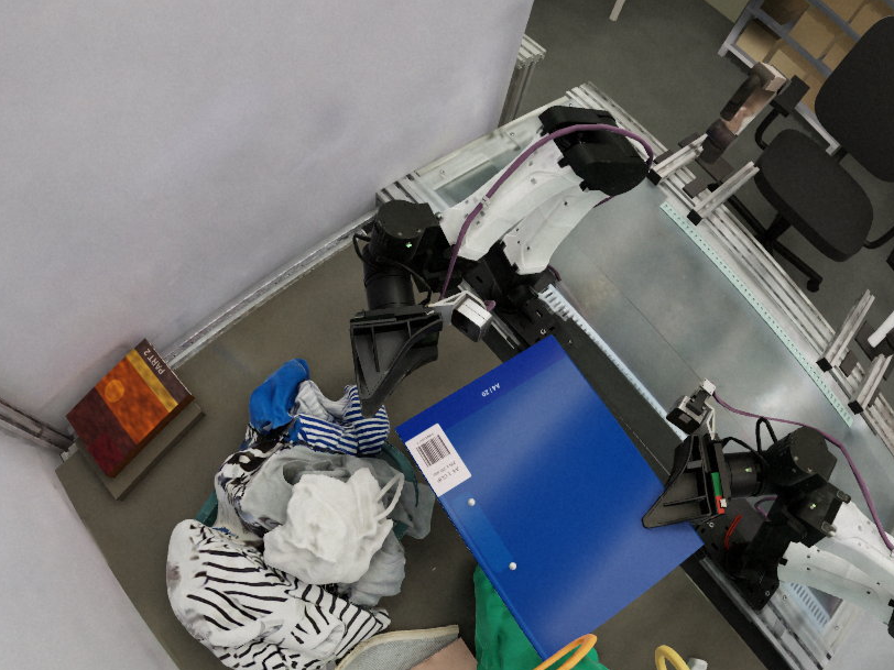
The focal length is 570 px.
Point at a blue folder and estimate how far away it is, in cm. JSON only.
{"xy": [571, 563], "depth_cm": 59.4}
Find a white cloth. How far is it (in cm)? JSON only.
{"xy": [349, 516], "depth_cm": 66.6}
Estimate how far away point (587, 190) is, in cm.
65.9
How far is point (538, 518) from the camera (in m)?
0.612
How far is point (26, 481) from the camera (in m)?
0.639
